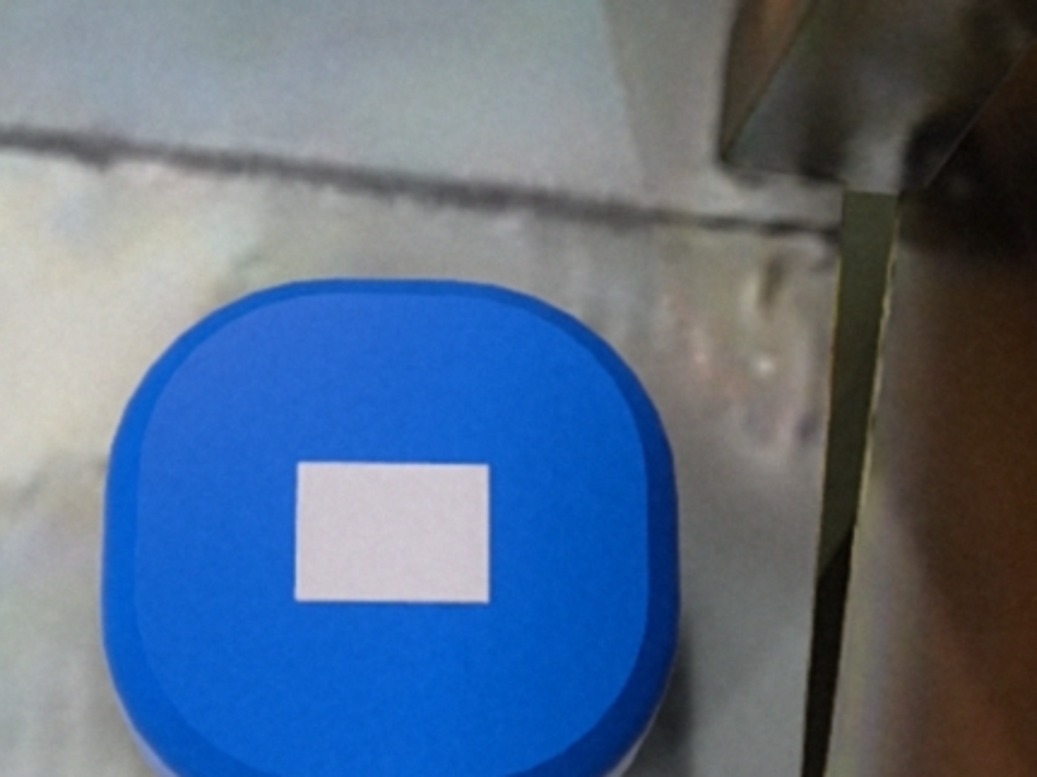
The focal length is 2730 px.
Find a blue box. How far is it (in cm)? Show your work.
Location: (441, 511)
Edge pixels: (101, 568), (680, 568)
Apparent size = 680 − 101 = 579 px
Real size ≈ 7.3 cm
Distance = focal length × real size ÷ apparent size = 2730 × 7.3 ÷ 579 = 34.4 cm
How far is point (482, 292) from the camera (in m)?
0.35
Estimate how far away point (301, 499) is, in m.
0.34
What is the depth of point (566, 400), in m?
0.35
